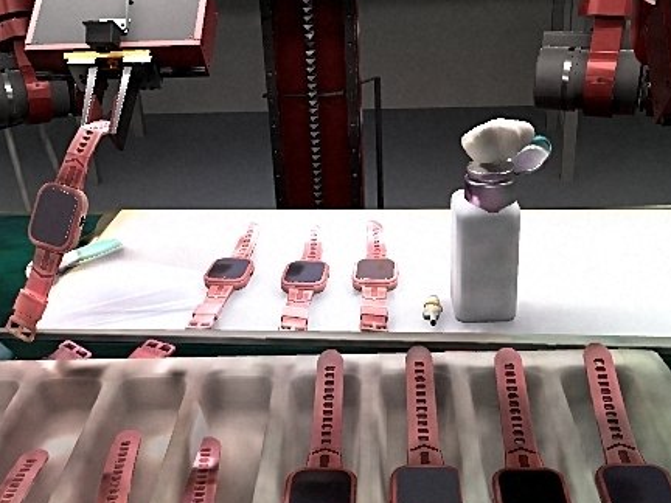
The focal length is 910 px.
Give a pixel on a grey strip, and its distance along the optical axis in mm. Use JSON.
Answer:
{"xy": [412, 337], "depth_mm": 765}

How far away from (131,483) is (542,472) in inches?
10.10

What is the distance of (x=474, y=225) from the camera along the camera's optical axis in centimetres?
76.5

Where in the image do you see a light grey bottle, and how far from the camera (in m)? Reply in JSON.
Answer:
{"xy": [485, 205], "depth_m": 0.760}

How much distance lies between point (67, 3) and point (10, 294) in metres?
0.298

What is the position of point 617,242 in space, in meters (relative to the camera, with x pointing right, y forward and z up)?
(0.288, 0.943, 0.008)

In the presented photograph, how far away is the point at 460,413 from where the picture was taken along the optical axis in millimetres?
588

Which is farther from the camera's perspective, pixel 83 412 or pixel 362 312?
pixel 362 312

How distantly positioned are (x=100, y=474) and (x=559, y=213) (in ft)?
2.047

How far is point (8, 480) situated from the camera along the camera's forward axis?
22.18 inches

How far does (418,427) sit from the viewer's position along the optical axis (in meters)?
0.595

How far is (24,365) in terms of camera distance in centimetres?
66.6

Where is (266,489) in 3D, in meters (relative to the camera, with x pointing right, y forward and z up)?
(-0.041, 0.527, -0.140)

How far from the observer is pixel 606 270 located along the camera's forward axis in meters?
0.888

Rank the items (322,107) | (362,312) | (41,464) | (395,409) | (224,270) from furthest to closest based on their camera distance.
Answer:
(322,107) → (224,270) → (362,312) → (395,409) → (41,464)

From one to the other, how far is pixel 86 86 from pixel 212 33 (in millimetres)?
123

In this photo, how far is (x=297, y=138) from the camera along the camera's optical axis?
55.97 inches

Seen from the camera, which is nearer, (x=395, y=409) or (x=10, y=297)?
(x=395, y=409)

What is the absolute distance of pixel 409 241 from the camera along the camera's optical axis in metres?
0.971
